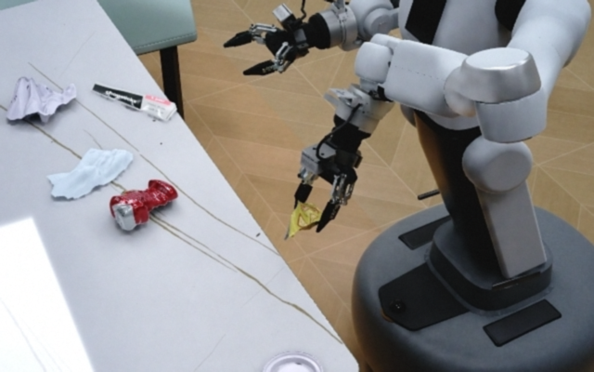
depth reading for the spot at (322, 367) = 1.66 m
range delta the spot at (66, 22) minus the crushed red can at (161, 192) = 0.48 m
farther of the crumpled yellow wrapper at (301, 221) and the spot at (474, 228) = the spot at (474, 228)
the pale blue crumpled tissue at (108, 165) camera range = 2.00 m
lens-to-spot at (86, 318) distance = 1.74 m
distant one of the spot at (336, 362), the spot at (106, 46) = the spot at (106, 46)
